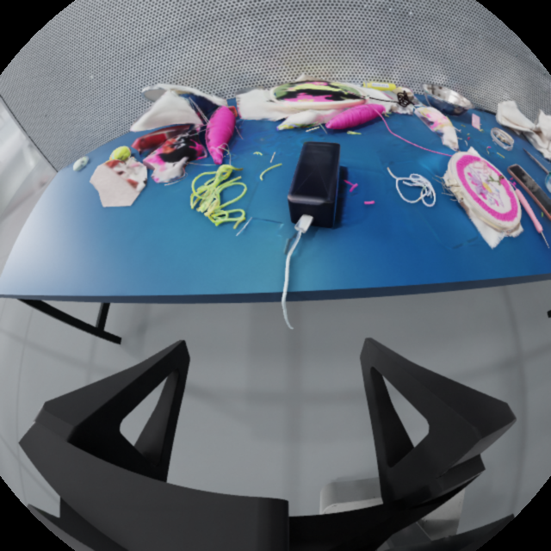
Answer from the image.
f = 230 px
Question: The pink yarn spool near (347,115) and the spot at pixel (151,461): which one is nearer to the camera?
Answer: spot at pixel (151,461)

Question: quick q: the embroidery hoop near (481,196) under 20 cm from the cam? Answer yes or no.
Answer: no

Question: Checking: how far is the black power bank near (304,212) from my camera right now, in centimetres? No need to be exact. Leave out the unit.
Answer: 26

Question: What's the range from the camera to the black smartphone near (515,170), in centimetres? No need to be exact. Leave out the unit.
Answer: 28

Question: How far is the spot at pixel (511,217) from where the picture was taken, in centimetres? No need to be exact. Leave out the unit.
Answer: 23

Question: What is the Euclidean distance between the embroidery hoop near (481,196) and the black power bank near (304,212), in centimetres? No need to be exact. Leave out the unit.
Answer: 29

